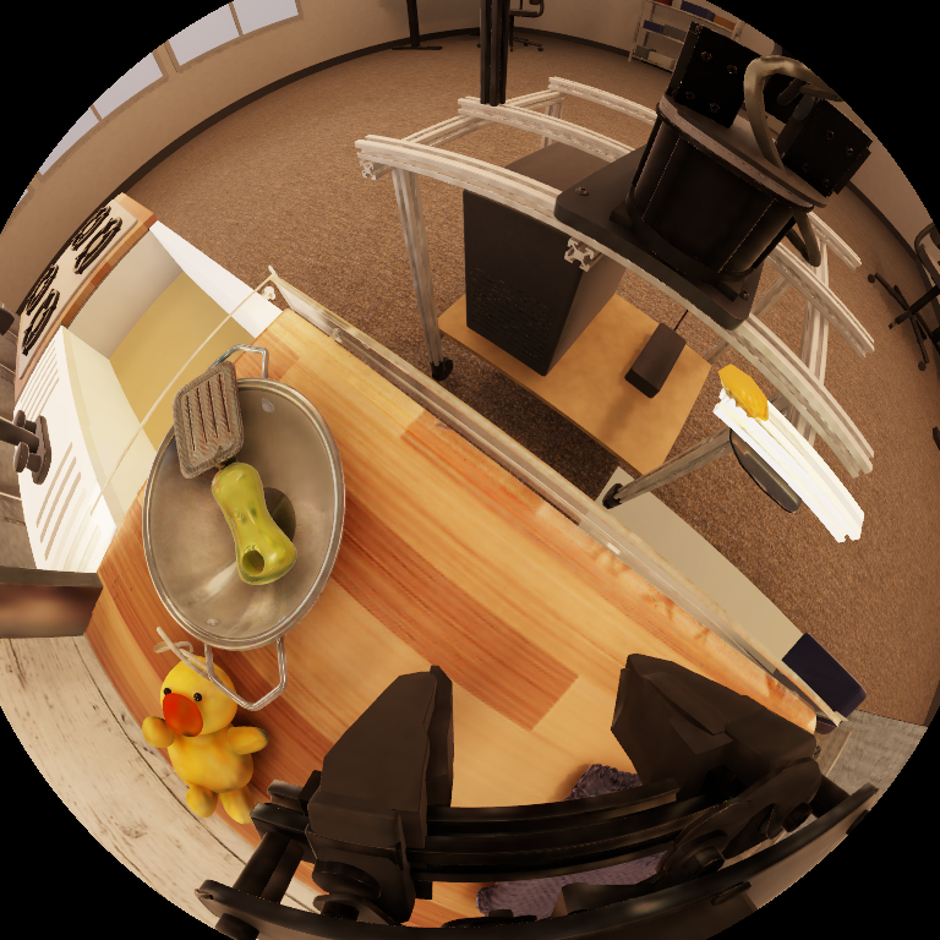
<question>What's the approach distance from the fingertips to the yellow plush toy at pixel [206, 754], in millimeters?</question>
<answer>roughly 14 mm</answer>
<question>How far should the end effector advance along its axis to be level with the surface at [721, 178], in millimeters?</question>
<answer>roughly 8 mm</answer>
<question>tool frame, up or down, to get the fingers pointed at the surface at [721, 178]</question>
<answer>up</answer>
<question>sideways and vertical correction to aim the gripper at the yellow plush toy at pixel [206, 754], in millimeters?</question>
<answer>left 123 mm / down 56 mm</answer>
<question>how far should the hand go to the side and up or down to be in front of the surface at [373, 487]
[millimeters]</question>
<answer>left 55 mm / up 55 mm</answer>
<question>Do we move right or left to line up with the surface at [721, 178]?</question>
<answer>right</answer>
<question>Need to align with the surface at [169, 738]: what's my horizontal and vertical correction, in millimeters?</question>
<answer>left 136 mm / down 48 mm</answer>
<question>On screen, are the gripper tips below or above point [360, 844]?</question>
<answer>above</answer>
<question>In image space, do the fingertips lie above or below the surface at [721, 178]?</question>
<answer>below</answer>
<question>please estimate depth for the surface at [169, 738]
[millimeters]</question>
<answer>roughly 79 mm</answer>
